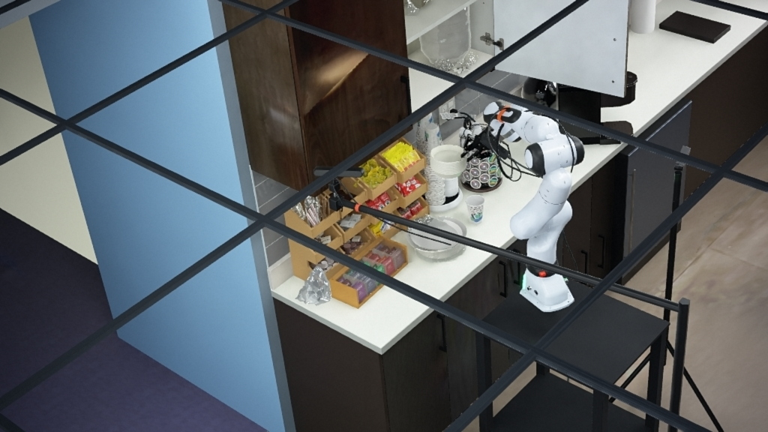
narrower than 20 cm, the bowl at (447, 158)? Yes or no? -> yes
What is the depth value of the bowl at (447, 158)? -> 485 cm
